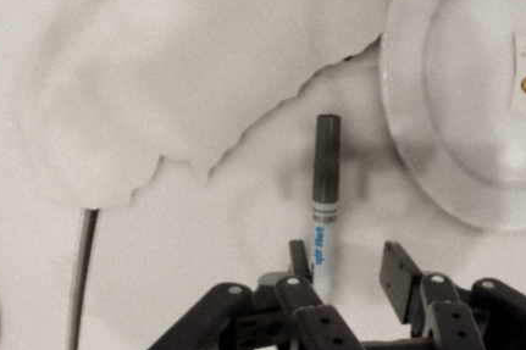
(1) Which way, and how far, should the hand shift sideways to be centered on the white napkin seen at [230, 20]? Report lengths in inches. Roughly is fine.
Solution: left 2
(2) Which way, and how far, should the hand shift sideways to be centered on the white plate seen at [444, 134]? Report lengths in inches. Roughly is fine.
Solution: right 3
(3) What is the current distance between the fingertips and point [348, 99]? Report lengths in inches. Roughly is fine.
Solution: 3
(4) In the gripper's own coordinates, how far up or down is the white napkin seen at [230, 20] from its approach axis? Report lengths in inches. Roughly is fine.
Solution: up 4
(5) how far forward must the claw go to be level with the white napkin seen at [230, 20]
Report lengths in inches. Roughly is fine.
Solution: 2
(6) If the gripper moves 2.5 inches in the direction it points, is it still short of the white plate seen at [444, 134], or not? Write 1 for yes and 0 for no.
Solution: 0
